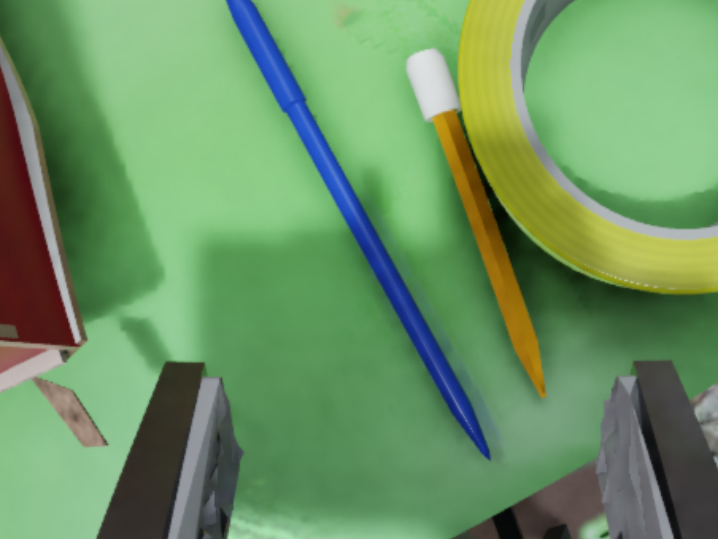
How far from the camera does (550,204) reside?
0.193m

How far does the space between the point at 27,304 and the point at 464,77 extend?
0.117 metres

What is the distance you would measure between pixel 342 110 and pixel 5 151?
0.100 meters

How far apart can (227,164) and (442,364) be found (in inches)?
3.56

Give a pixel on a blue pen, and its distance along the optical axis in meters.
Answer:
(355, 217), 0.240 meters

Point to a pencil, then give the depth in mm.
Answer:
[434, 75], 231 mm

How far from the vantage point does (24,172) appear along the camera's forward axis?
208mm

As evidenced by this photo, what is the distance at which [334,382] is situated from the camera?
9.79 inches

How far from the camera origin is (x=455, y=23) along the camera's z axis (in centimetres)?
24.1

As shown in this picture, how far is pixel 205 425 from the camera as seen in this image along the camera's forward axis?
8.1 cm

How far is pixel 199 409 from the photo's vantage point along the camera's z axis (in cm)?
8.3

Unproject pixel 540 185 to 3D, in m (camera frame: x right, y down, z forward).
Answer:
(0.043, -0.020, 0.194)

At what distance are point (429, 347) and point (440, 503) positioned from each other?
0.049m

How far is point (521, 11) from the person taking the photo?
0.195 meters

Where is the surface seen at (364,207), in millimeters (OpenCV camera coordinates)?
(2, -18, 247)

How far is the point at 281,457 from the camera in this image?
25.2 cm
